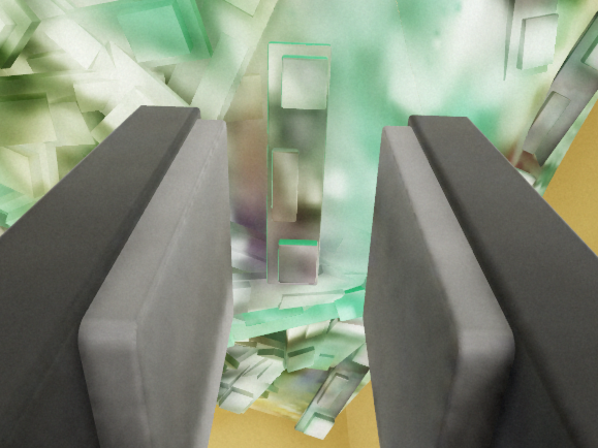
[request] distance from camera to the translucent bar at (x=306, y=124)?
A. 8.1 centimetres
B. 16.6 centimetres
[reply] A
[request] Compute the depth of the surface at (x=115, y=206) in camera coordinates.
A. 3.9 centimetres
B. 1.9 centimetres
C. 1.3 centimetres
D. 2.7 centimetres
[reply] A
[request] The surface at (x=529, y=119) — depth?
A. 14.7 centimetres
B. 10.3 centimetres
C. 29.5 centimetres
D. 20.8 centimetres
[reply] B
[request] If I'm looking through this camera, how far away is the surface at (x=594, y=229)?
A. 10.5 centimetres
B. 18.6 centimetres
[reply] A
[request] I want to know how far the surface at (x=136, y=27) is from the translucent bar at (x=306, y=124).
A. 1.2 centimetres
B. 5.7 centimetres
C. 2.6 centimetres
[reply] C
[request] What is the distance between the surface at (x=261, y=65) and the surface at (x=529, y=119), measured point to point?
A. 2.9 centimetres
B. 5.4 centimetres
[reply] B
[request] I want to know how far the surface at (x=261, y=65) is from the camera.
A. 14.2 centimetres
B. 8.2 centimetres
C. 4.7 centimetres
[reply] B
